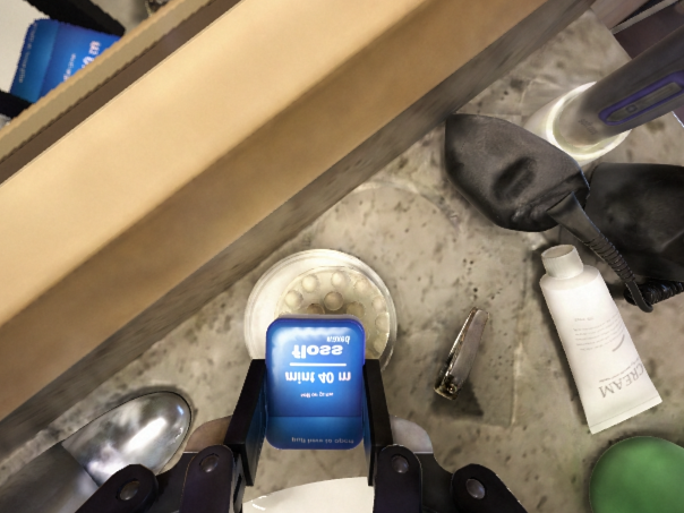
> I'd like to know the distance between point (673,439) and the electric toothbrush near (674,57). Report lengths in m.
0.221
> From where this photo was taken, how far away is point (395,62), in m?
0.072
> Determine whether the white tube near (616,375) is located at a distance greater than 0.09 metres from the camera.
Yes
> What's the z-distance of the electric toothbrush near (674,57) from the camera, in m?
0.116
> From the camera, how far is the nail clipper near (462,351), in m?
0.181
> Depth check: is point (373,206) in front of the blue floss case near (326,366) from the camera's point of view?
No
> Where along the depth axis is point (268,454), counting from the camera, in m?
0.190
